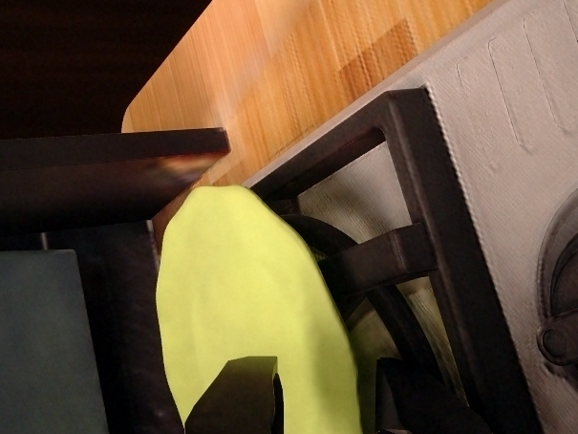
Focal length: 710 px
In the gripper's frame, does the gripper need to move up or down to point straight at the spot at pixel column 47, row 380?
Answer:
For pointing at the spot at pixel column 47, row 380, the required vertical shift in the gripper frame is down.
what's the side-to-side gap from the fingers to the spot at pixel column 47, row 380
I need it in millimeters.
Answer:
90 mm left to line up with the spot at pixel column 47, row 380.
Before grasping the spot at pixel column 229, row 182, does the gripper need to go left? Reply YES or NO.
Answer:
YES
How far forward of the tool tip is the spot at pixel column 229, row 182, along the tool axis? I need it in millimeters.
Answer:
About 114 mm, forward only.
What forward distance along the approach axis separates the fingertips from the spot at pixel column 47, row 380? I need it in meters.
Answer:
About 0.091 m, forward only.
